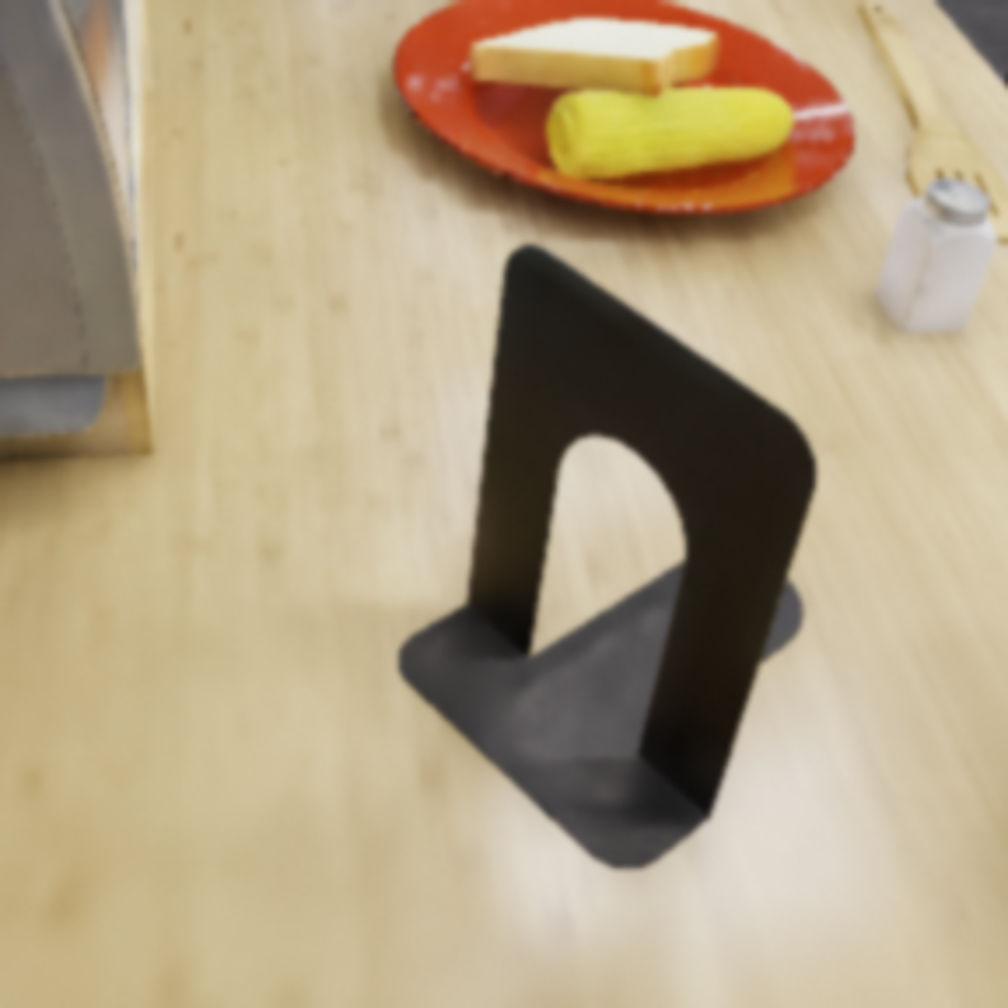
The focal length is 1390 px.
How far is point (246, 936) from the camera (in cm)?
39.0
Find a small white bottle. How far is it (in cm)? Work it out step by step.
Position in the image: (953, 225)
Opposite edges: (913, 332), (963, 182)
Size in the image = sqrt((963 - 913)^2 + (332 - 182)^2) = 158 px
True size ≈ 7.4 cm
Distance = focal length * true size / size in the image = 1390 * 7.4 / 158 = 65.1 cm
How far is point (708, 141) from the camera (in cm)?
73.6
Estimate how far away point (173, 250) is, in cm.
62.7
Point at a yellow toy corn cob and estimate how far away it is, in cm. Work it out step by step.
Position in the image: (593, 117)
Opposite edges: (668, 87), (671, 167)
Size in the image = sqrt((671 - 668)^2 + (167 - 87)^2) = 80 px
True size ≈ 4.1 cm
Distance = focal length * true size / size in the image = 1390 * 4.1 / 80 = 71.2 cm
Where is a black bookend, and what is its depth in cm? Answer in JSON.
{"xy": [593, 726], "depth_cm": 46.4}
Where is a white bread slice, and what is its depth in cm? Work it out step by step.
Position in the image: (624, 68)
Opposite edges: (472, 42), (713, 66)
Size in the image = sqrt((713 - 472)^2 + (66 - 42)^2) = 242 px
True size ≈ 13.2 cm
Distance = focal length * true size / size in the image = 1390 * 13.2 / 242 = 75.8 cm
